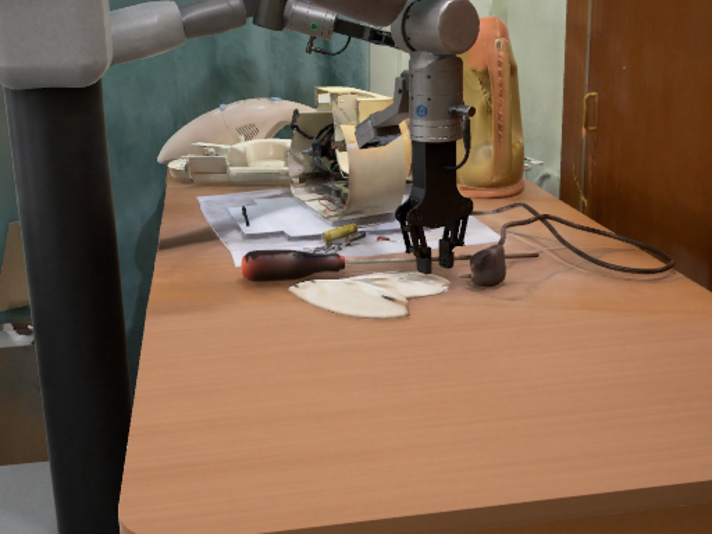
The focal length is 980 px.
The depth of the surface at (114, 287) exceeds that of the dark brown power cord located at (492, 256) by 0.337 meters.
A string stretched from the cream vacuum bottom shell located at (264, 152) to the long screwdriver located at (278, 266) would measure 0.615 meters.
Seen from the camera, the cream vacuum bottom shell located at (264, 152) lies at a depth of 1.678 meters.
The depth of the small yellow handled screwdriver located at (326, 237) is 1.251 meters.
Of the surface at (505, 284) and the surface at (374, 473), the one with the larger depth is the surface at (505, 284).
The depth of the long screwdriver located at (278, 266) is 1.099 meters.
